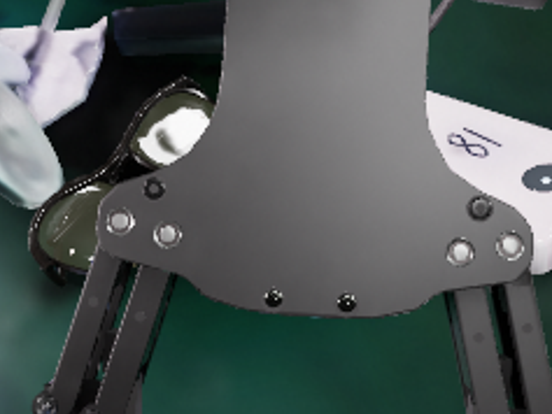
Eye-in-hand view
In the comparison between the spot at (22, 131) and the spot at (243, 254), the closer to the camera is the spot at (243, 254).
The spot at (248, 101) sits 8 inches from the camera.
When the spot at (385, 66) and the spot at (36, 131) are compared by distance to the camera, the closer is the spot at (385, 66).
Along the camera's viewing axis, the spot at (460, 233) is 8 inches out.
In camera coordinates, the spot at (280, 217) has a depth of 8 inches.
